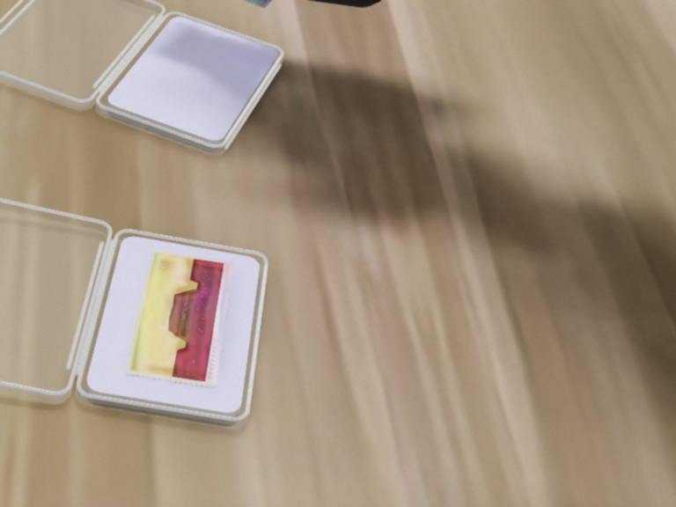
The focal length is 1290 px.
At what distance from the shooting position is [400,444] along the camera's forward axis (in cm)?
43.7

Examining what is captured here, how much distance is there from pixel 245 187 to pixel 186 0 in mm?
133

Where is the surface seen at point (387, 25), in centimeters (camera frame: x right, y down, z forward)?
(2.4, -11.0, 62.4)

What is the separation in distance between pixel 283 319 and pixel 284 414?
0.145 ft

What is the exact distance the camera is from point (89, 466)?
1.332ft

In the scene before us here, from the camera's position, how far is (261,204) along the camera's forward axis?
20.15 inches

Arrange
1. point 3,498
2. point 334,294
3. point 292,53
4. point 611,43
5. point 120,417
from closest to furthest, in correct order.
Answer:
point 3,498 → point 120,417 → point 334,294 → point 292,53 → point 611,43

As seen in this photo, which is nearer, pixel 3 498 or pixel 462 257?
pixel 3 498

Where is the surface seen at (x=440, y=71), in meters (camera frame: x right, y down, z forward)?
(0.048, -0.085, 0.604)

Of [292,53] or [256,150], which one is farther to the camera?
[292,53]

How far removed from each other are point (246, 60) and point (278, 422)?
0.653 ft

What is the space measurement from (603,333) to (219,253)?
150 millimetres

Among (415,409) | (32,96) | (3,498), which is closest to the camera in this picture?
(3,498)

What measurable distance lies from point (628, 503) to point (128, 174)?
8.91 inches

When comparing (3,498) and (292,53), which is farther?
(292,53)

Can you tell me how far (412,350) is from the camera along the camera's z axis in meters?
0.47

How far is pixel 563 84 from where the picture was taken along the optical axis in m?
0.62

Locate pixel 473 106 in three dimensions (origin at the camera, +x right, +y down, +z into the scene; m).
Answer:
(0.062, -0.067, 0.589)

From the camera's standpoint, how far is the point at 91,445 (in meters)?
0.41

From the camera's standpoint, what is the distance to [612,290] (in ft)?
1.69

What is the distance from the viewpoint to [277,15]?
2.009ft

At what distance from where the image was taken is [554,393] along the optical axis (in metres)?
0.47

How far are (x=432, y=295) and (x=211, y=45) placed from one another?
16.4cm
